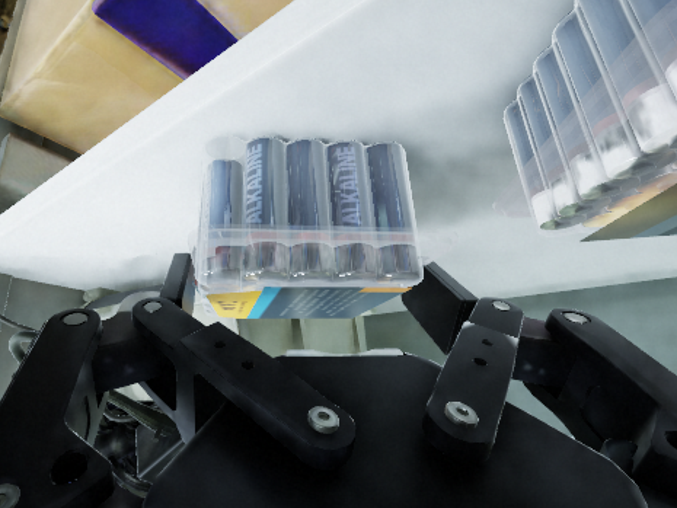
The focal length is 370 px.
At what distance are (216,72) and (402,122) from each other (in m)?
0.063

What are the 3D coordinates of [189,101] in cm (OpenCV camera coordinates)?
(-4.9, -5.0, 11.2)

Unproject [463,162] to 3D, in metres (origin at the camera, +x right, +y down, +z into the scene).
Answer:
(0.045, -0.037, 0.162)

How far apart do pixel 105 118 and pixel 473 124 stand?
0.261m

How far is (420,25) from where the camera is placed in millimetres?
97

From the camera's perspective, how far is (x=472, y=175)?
0.173 meters

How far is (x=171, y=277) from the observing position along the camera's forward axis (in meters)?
0.113

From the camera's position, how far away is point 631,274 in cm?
36.3

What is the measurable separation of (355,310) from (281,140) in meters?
0.079

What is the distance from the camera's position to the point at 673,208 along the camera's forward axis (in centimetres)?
10.6

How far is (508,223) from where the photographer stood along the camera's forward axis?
230 mm

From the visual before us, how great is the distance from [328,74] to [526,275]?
11.31 inches

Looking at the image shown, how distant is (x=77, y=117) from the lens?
24.8 cm

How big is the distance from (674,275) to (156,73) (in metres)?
0.436

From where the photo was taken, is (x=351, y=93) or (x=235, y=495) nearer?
(x=235, y=495)

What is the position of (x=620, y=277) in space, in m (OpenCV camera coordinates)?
(0.219, 0.018, 0.371)

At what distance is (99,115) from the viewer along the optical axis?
25.1 centimetres

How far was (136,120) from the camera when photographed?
12.6 cm

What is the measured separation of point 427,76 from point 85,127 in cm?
27.5
